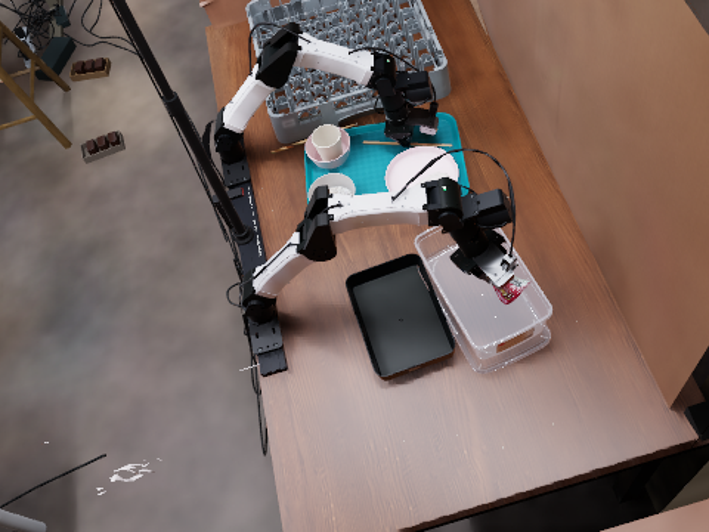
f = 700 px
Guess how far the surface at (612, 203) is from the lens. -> 4.5 feet
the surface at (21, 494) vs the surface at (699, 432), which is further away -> The surface at (21, 494)
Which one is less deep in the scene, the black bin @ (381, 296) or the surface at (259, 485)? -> The black bin @ (381, 296)
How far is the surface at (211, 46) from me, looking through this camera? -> 7.2 feet
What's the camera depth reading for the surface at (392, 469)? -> 4.7 feet
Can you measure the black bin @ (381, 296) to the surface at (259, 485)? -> 3.1 feet
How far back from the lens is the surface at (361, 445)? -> 4.8 feet
